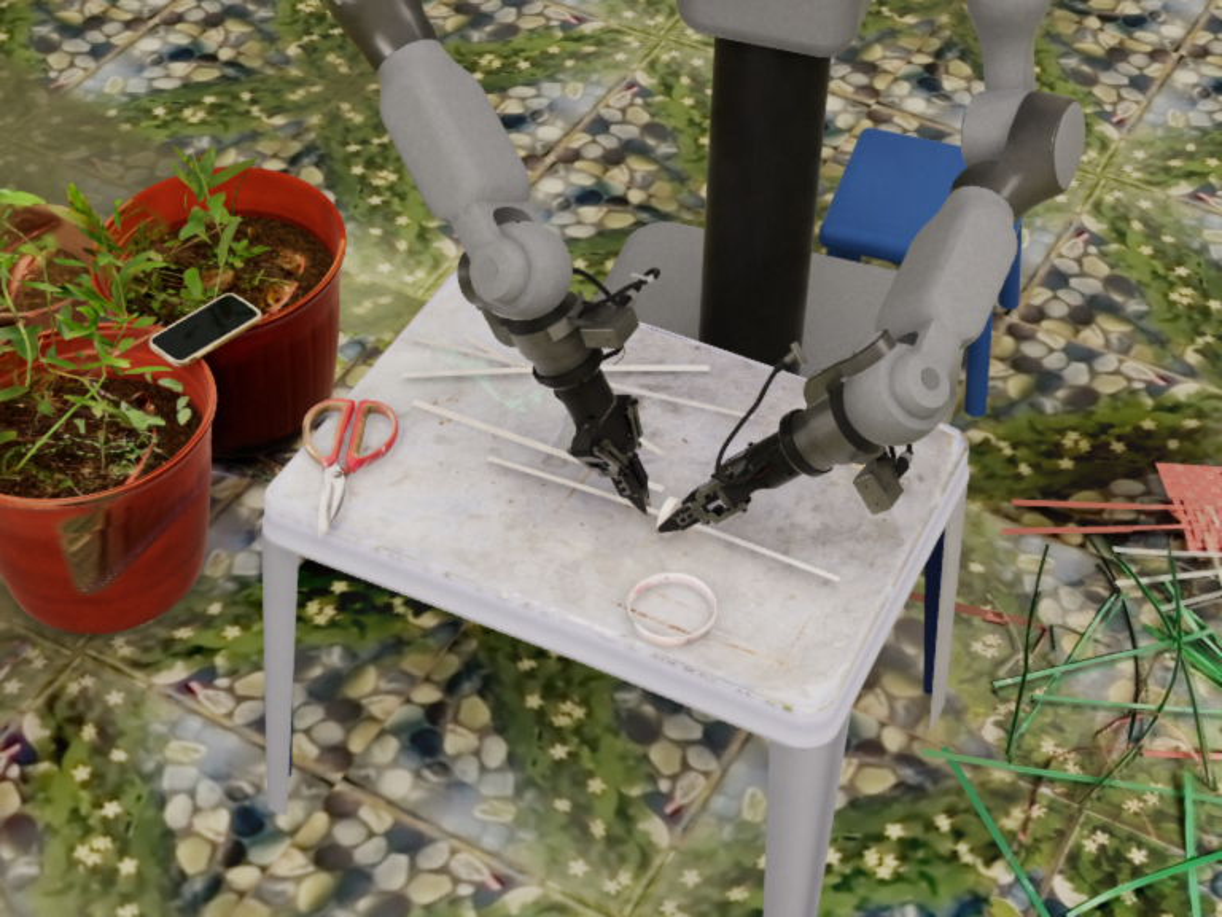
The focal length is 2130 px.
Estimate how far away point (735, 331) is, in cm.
255.9
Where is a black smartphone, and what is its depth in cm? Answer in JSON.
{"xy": [196, 328], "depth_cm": 274.0}
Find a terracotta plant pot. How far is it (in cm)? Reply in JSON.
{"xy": [108, 373], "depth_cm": 280.4}
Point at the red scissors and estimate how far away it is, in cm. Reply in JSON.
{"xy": [331, 492], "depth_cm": 221.1}
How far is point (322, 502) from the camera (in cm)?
220.7
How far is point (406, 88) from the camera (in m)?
2.049
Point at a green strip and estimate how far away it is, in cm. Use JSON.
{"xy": [939, 753], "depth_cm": 260.9}
